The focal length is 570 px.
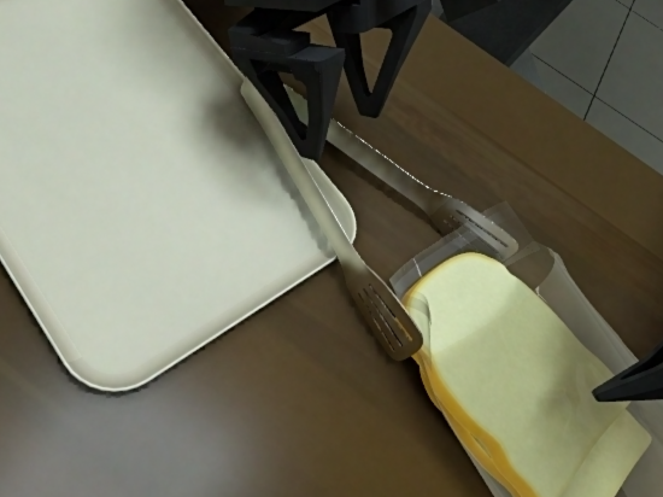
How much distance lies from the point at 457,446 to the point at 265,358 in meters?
0.132

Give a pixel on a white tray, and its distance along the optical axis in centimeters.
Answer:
(118, 199), 34.9 centimeters

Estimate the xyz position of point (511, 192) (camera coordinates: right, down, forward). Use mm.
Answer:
(142, -46, 504)

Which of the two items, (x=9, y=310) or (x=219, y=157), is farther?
(x=219, y=157)

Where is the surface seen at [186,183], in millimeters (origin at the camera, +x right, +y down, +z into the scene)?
(-100, -44, 376)

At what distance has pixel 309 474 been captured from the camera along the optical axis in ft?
1.076

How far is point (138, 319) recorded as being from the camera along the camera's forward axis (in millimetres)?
321

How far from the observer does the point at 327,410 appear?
0.350m

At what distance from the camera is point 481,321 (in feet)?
1.278

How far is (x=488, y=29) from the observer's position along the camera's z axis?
32.78 inches

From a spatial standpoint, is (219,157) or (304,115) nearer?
(219,157)

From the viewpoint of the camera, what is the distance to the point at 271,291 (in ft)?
1.196

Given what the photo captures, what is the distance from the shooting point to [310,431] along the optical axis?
1.114ft

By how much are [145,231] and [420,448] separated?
0.217 m

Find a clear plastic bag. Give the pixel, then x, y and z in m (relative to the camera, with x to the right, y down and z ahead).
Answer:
(529,409), at (0.104, 0.088, 0.338)

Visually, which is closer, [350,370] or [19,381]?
[19,381]

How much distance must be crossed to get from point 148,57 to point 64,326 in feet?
0.725

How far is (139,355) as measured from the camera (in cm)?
31.2

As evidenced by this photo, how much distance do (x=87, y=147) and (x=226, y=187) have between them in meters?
0.098
